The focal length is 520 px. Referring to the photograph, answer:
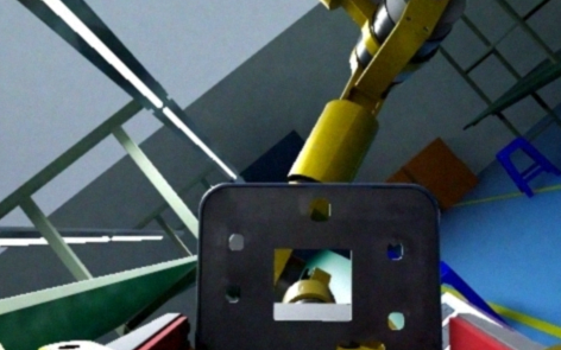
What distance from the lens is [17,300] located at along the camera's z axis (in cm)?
64.9

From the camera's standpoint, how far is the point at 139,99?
1877mm

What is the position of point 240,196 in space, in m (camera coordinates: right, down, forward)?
(-0.012, 0.007, 0.162)

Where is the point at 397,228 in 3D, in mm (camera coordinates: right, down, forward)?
(36, 16, 158)

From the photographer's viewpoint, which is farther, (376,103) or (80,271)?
(80,271)

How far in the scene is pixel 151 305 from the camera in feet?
6.410

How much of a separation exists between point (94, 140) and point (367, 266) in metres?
2.015

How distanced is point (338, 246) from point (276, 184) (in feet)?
0.088

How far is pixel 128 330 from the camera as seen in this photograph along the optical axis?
6.369ft

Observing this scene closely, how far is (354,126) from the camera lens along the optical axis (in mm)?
544

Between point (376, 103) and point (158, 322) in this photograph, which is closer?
point (158, 322)

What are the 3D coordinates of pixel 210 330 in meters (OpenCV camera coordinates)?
(-0.021, 0.047, 0.159)

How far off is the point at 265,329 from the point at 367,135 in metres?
0.416

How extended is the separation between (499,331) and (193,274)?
74.72 inches

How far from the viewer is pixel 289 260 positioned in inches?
19.24

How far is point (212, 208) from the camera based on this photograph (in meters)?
0.162

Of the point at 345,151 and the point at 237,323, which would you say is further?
the point at 345,151

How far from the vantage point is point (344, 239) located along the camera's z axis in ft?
0.522

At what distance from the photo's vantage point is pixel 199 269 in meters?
0.159

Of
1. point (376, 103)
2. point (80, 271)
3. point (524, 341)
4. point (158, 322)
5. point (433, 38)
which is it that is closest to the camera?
point (524, 341)

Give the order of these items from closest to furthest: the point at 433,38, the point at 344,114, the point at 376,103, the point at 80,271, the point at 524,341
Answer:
the point at 524,341 → the point at 433,38 → the point at 344,114 → the point at 376,103 → the point at 80,271

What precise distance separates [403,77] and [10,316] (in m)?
0.539

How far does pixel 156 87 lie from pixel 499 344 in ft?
6.133
